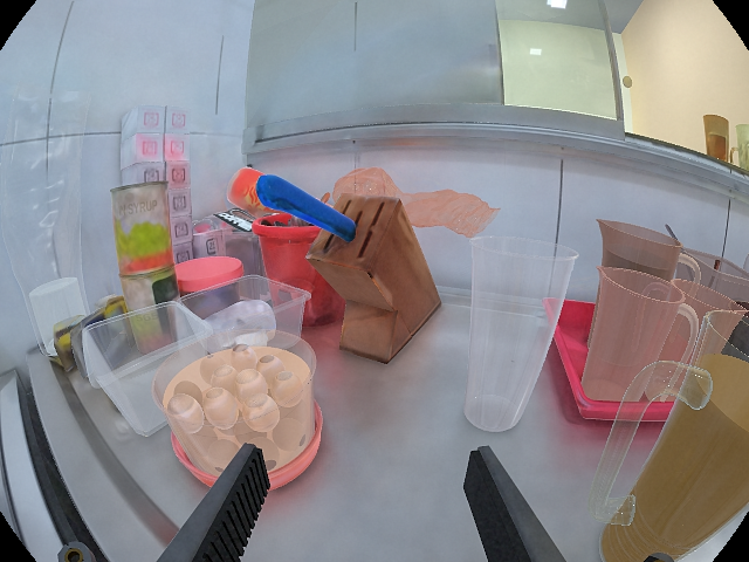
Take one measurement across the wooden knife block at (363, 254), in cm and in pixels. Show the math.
Physical span ~ 19.9 cm
Endpoints: (341, 193), (400, 351)
Apparent span = sqrt((400 - 341)**2 + (351 - 193)**2) = 169 px
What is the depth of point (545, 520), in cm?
13.8
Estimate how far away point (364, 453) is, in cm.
21.6
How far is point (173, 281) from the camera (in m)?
0.341
